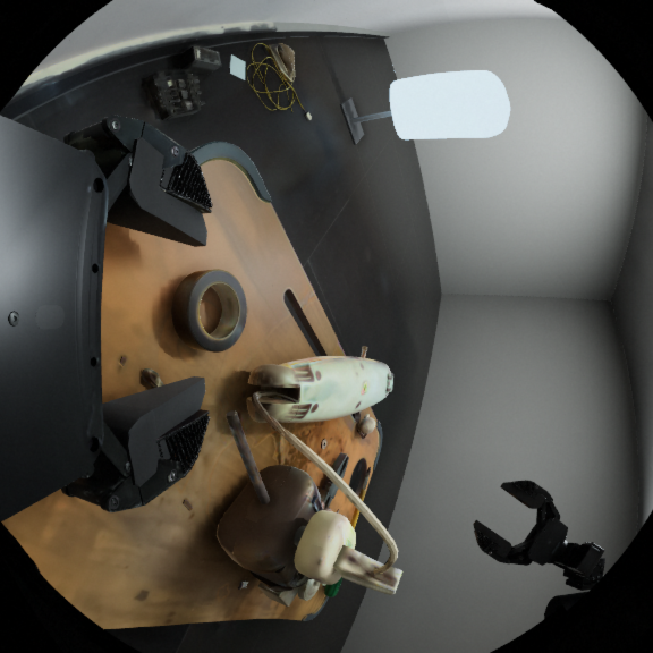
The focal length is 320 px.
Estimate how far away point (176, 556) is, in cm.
18.5
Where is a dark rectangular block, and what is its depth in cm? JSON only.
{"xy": [168, 95], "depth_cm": 59.7}
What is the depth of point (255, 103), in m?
0.927
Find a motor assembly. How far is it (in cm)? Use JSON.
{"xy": [266, 531], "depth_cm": 20.2}
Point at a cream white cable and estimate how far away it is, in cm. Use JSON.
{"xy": [338, 478], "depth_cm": 16.6}
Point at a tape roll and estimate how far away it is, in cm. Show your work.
Position in the image: (225, 288)
Endpoints: (209, 269), (209, 351)
Size in the image = 351 - 269 = 82 px
Real size ~ 5.3 cm
Distance = focal length * real size / size in the image = 320 * 5.3 / 82 = 20.7 cm
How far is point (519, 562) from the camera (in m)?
0.371
